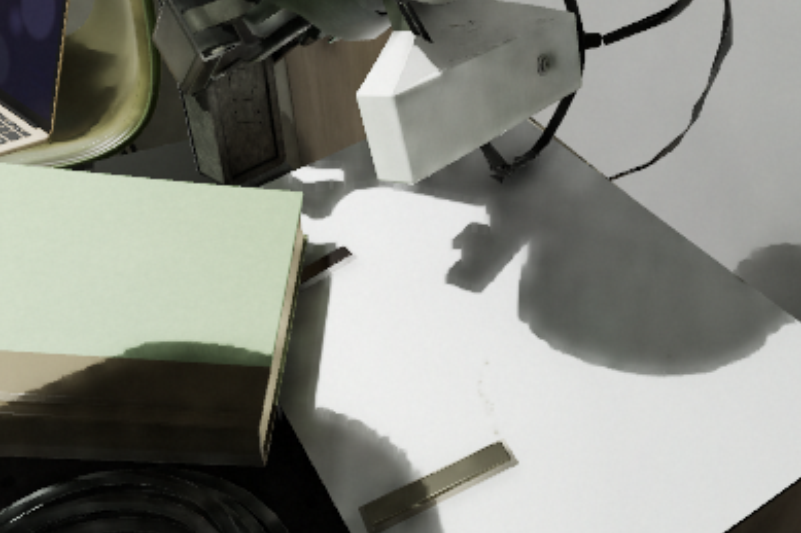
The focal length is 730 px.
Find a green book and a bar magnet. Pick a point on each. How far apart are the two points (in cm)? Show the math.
Green book: pixel (141, 340), depth: about 28.2 cm
Bar magnet: pixel (416, 503), depth: about 26.8 cm
Difference in the image plane: about 12.4 cm
Depth difference = 28.2 - 26.8 = 1.4 cm
Distance = sqrt(difference in the image plane^2 + depth difference^2) = sqrt(12.4^2 + 1.4^2) = 12.5 cm
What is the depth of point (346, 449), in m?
0.292
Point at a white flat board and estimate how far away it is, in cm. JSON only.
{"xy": [503, 295], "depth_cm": 33.6}
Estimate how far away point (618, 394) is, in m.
0.293
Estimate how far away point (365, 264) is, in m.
0.362
